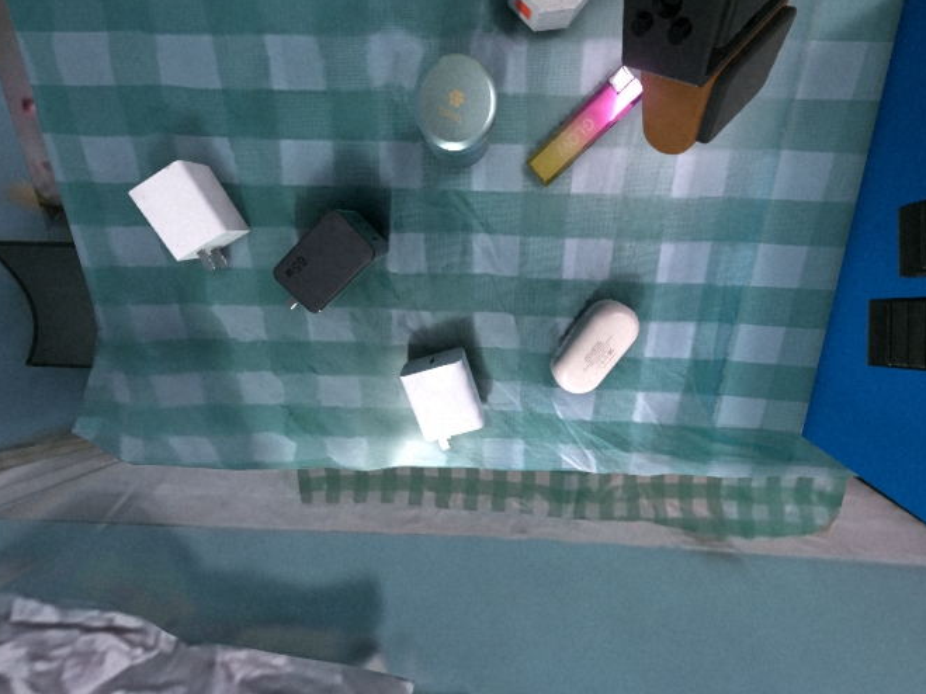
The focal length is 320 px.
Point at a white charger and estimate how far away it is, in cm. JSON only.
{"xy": [436, 382], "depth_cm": 24.2}
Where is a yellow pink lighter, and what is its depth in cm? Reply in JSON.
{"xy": [547, 169], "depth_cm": 21.7}
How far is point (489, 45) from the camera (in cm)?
20.7
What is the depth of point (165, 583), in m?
0.595
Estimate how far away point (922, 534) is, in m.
0.727
